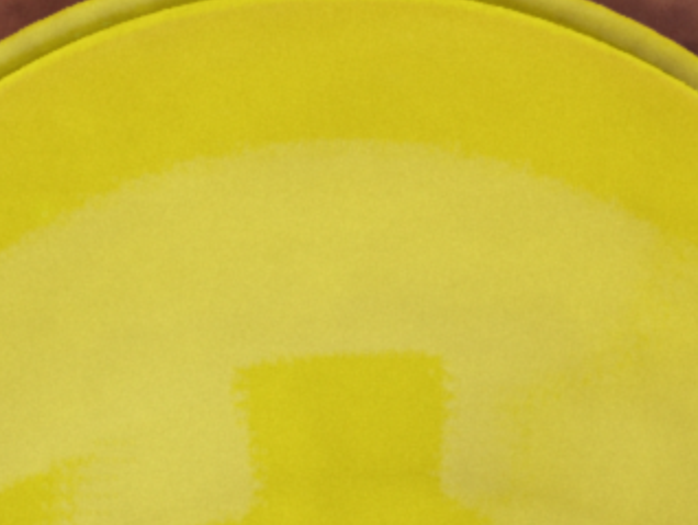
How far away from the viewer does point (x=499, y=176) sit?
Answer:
7.6 centimetres.
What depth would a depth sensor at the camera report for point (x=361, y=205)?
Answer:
7.3 centimetres.
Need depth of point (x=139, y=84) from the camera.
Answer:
8.5 centimetres.
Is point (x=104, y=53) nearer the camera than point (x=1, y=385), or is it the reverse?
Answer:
Point (x=1, y=385).
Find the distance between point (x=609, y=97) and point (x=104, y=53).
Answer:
3.6 centimetres.
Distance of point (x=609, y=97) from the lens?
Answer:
8.7 centimetres.
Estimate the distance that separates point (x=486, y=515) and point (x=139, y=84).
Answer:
3.6 centimetres.
